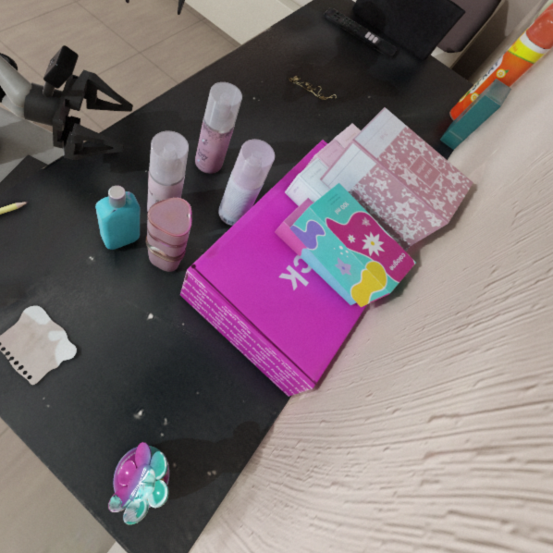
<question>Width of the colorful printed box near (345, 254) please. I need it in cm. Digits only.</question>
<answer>9</answer>
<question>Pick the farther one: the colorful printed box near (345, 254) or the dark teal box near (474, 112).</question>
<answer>dark teal box</answer>
